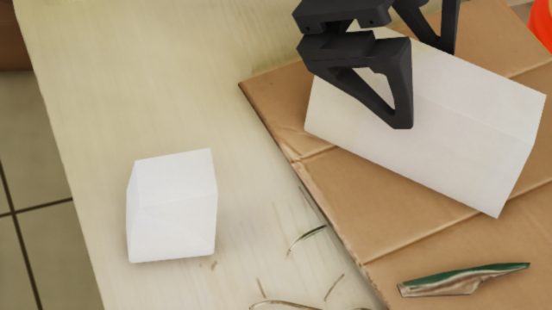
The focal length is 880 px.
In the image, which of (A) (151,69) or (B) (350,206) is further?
(A) (151,69)

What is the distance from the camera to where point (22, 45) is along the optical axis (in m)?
0.920

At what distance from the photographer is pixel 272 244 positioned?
1.912 feet

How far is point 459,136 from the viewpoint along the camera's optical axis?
1.865 feet

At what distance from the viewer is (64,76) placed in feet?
2.128

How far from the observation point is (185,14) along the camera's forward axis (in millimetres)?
698

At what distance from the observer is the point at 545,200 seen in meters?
0.616

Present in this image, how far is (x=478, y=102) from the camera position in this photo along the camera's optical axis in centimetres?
56.4

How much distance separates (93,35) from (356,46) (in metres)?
0.251

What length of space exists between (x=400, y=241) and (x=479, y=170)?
0.230 feet

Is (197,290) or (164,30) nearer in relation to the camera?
(197,290)

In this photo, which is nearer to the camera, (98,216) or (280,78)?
(98,216)

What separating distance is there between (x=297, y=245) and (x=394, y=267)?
6.6cm

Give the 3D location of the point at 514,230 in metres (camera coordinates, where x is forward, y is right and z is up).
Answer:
(0.598, 0.163, -0.051)

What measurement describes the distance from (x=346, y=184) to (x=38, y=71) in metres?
0.242

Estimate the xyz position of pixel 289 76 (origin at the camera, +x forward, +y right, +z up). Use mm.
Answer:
(665, 10, 60)

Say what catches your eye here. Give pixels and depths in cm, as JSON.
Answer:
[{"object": "thin curved brown strand", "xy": [304, 306], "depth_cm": 55.5}]

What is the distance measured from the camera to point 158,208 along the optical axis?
0.508 m
